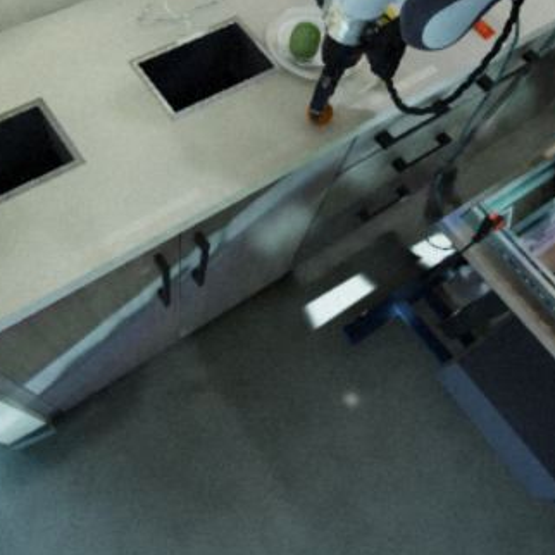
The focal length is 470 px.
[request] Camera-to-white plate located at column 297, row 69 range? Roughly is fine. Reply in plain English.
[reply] Its depth is about 1.05 metres.
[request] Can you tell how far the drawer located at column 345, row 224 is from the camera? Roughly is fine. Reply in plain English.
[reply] Roughly 1.77 metres from the viewpoint.
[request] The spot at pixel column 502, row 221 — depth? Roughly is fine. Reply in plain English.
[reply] Looks like 0.98 metres.
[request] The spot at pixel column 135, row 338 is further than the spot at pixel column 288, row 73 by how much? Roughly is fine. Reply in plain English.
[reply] 0.23 metres more distance.
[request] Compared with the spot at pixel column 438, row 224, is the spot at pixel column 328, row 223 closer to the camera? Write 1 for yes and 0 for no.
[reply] 0
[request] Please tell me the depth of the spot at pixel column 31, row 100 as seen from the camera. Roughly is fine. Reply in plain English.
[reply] 0.91 metres from the camera.
